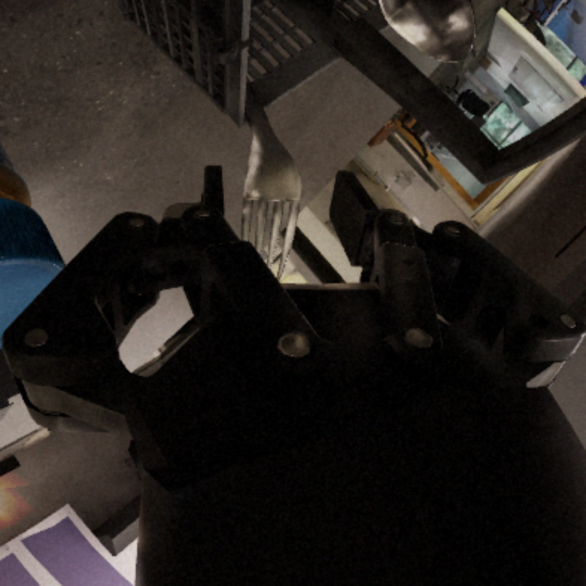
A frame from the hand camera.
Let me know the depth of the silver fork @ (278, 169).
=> 16.2 cm.
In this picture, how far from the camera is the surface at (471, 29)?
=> 12.7 cm.
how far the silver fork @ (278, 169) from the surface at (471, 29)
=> 9.4 cm.
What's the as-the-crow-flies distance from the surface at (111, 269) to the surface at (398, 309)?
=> 6.5 cm.
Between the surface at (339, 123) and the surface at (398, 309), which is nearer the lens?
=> The surface at (398, 309).
